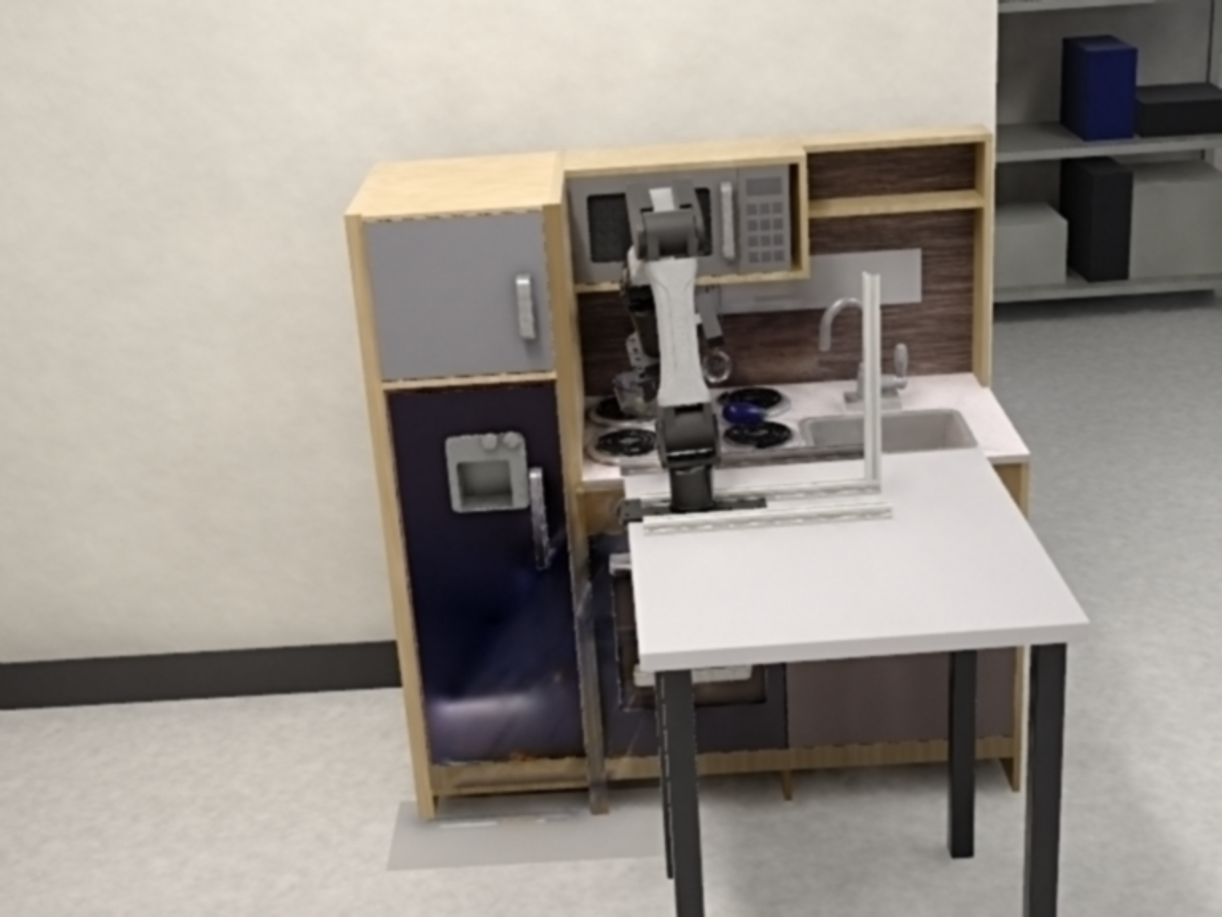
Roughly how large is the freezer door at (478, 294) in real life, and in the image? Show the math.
Physical size ≈ 25.8 cm
Edges: (372, 301), (548, 290)
Size in pixels = √((548 - 372)² + (301 - 290)²) = 176 px
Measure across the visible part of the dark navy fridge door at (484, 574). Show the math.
Physical size ≈ 25.0 cm
Edges: (410, 581), (570, 568)
Size in pixels = √((570 - 410)² + (581 - 568)²) = 161 px
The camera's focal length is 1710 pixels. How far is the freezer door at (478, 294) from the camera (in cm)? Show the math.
Depth = focal length · physical size / size in pixels = 1710 · 25.8 / 176 = 250.7 cm
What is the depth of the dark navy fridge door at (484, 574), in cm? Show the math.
Depth = focal length · physical size / size in pixels = 1710 · 25.0 / 161 = 265.5 cm
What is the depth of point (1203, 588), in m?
3.42
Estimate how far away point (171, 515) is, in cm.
313.0
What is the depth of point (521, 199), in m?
2.48
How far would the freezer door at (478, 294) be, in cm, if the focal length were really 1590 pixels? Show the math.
Depth = focal length · physical size / size in pixels = 1590 · 25.8 / 176 = 233.1 cm
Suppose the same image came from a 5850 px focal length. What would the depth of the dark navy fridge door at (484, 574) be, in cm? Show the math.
Depth = focal length · physical size / size in pixels = 5850 · 25.0 / 161 = 908.4 cm
